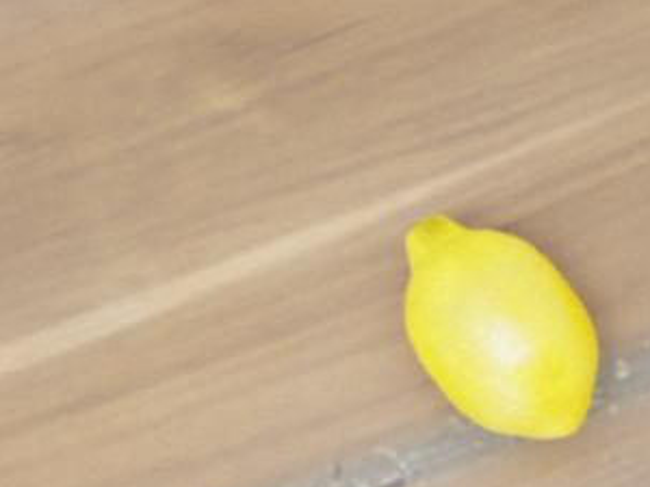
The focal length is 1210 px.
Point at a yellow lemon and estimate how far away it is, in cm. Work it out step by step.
Position in the image: (477, 356)
Edge pixels: (501, 232), (501, 432)
Span in pixels = 432 - 232 = 200 px
Actual span ≈ 6.7 cm
Depth = focal length * actual span / span in pixels = 1210 * 6.7 / 200 = 40.5 cm
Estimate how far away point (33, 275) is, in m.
0.484
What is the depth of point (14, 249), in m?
0.489
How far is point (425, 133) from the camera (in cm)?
47.5
